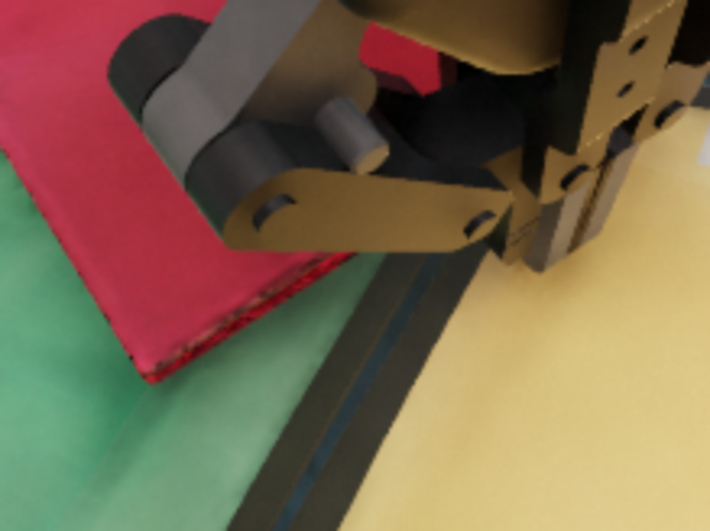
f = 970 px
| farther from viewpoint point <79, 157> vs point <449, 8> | point <79, 157> |
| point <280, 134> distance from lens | 98 mm |
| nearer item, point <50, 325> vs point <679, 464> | point <679, 464> |
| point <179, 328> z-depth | 180 mm |
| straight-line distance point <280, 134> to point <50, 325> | 120 mm |
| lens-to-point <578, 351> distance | 184 mm |
